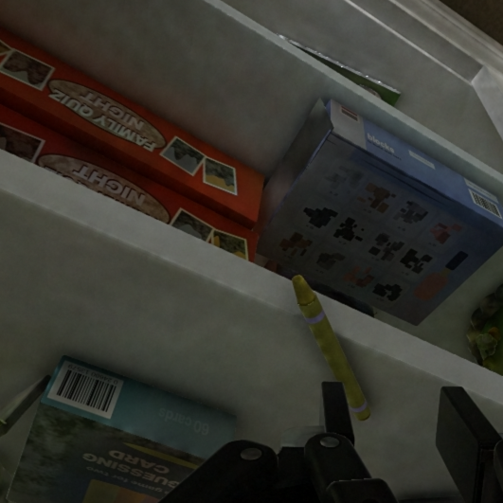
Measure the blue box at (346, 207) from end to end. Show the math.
Physical size ≈ 20.5 cm
Endpoints: (277, 166), (467, 278)
Size in the image = √((467 − 277)² + (278 − 166)²) = 221 px
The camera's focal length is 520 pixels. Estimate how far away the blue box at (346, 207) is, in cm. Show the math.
Depth = focal length × physical size ÷ size in the image = 520 × 20.5 ÷ 221 = 48.2 cm
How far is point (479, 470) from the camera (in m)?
0.132
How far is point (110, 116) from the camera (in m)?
0.414
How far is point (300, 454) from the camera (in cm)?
12.7
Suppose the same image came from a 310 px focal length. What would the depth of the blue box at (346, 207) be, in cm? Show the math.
Depth = focal length × physical size ÷ size in the image = 310 × 20.5 ÷ 221 = 28.8 cm
